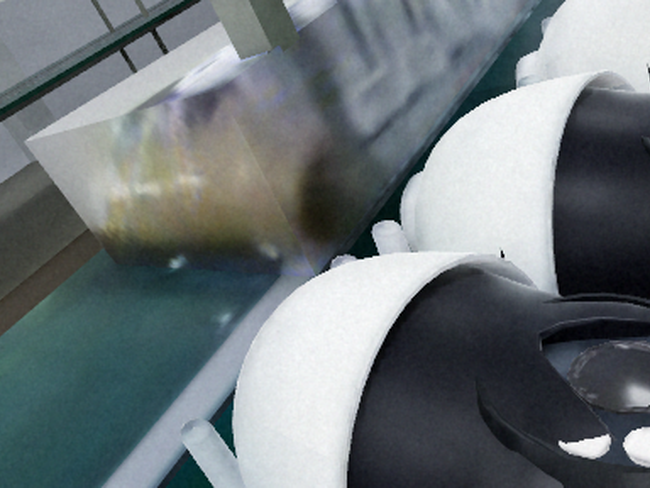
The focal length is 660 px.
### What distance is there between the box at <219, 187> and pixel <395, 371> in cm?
40.3

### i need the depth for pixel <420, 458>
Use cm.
13.9

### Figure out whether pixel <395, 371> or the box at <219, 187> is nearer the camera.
pixel <395, 371>

